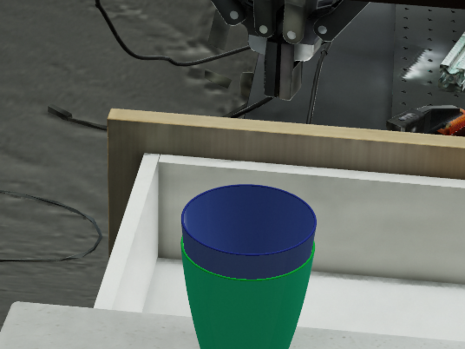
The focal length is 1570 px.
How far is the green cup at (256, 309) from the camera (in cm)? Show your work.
Physical size ≈ 6.4 cm
Edges: (190, 306), (300, 311)
Size in the image = √((300 − 190)² + (311 − 306)²) = 110 px
Distance from the camera = focal length × physical size ÷ size in the image = 1570 × 6.4 ÷ 110 = 91.3 cm
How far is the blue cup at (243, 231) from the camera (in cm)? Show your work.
Physical size ≈ 7.5 cm
Edges: (182, 231), (315, 231)
Size in the image = 315 − 182 = 133 px
Distance from the camera = focal length × physical size ÷ size in the image = 1570 × 7.5 ÷ 133 = 88.5 cm
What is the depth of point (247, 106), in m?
1.523
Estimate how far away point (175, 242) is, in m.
1.323
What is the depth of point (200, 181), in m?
1.290
